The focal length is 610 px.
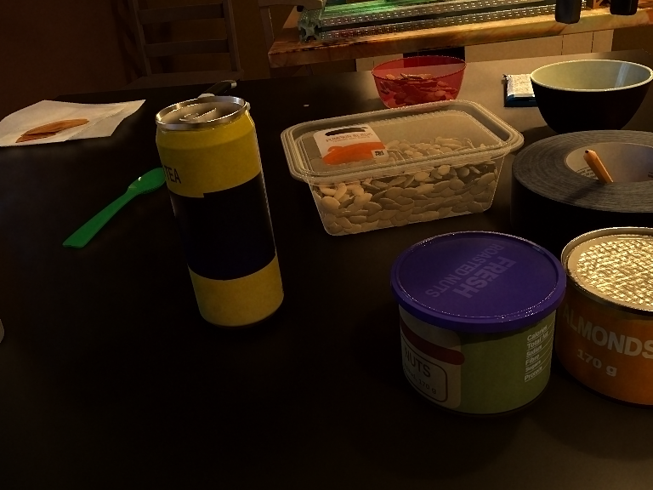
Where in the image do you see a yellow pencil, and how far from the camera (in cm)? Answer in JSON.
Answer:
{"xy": [598, 164], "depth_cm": 37.4}

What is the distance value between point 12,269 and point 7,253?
3.5 centimetres

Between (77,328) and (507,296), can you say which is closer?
(507,296)

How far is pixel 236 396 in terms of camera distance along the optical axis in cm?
35.3

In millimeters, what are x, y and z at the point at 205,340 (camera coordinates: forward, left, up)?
(404, 80, -63)

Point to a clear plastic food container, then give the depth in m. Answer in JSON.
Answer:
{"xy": [411, 159], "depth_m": 0.466}

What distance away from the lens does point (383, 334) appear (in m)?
0.39

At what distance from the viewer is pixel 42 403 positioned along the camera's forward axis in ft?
1.20

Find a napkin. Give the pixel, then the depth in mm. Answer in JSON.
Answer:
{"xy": [60, 111], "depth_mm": 955}

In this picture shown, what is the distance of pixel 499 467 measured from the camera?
291 mm

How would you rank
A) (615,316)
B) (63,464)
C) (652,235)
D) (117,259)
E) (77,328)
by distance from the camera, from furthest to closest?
(117,259) > (77,328) > (652,235) > (63,464) > (615,316)

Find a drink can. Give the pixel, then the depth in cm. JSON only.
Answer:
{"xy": [216, 208], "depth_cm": 35.9}

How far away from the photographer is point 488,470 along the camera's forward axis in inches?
11.42

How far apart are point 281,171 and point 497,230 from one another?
0.832ft

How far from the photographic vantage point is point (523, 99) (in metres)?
0.74

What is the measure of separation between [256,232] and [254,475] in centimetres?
14.4

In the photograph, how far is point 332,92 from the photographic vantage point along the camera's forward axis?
0.90 meters

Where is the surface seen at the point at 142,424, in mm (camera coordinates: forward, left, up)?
(342, 103, -101)

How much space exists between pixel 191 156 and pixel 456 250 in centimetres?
15.8

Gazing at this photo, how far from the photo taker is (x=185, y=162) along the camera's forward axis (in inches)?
13.62

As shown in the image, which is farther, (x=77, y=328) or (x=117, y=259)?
(x=117, y=259)
